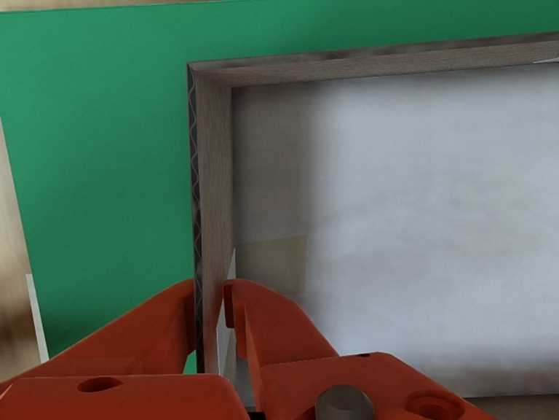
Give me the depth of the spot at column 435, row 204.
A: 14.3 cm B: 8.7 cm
A
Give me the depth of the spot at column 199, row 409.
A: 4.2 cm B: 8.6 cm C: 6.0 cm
A
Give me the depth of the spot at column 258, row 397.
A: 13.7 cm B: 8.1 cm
B
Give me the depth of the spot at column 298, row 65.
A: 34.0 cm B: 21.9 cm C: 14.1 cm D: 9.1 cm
D
